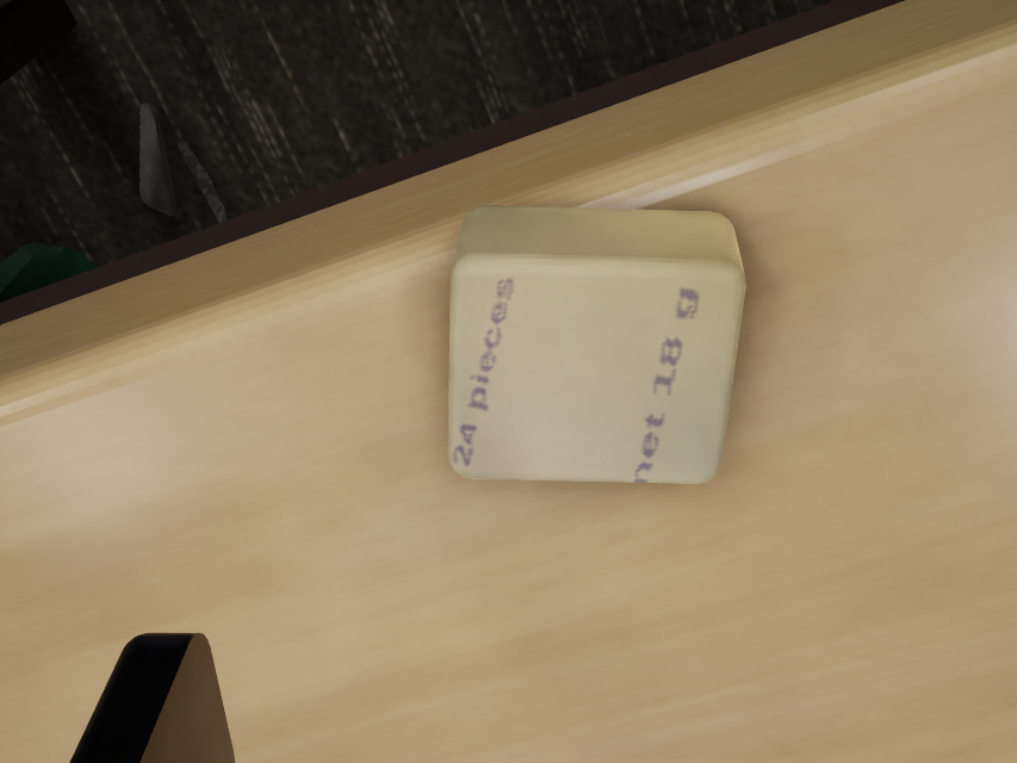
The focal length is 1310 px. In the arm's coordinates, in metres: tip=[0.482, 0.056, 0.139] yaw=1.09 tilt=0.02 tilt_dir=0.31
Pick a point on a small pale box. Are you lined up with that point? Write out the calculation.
Small pale box: at (574, 302)
Going straight down, the gripper lands at: (630, 347)
Error right in the image ≈ -0.008 m
Error up in the image ≈ 0.007 m
Image right, in the arm's axes = (cos(yaw), sin(yaw)) = (cos(1.09), sin(1.09)) = (0.462, 0.887)
Image up, in the arm's axes = (-sin(yaw), cos(yaw)) = (-0.887, 0.462)
Move = error right * image right + error up * image up = -0.008 * (0.462, 0.887) + 0.007 * (-0.887, 0.462) = (-0.010, -0.004) m
Goal = tip + move = (0.482, 0.056) + (-0.010, -0.004) = (0.472, 0.052) m
Length of the move = sqrt((-0.010)^2 + (-0.004)^2) = 0.011 m
Lined up (within 0.02 m)? 0.011 < 0.02, so yes
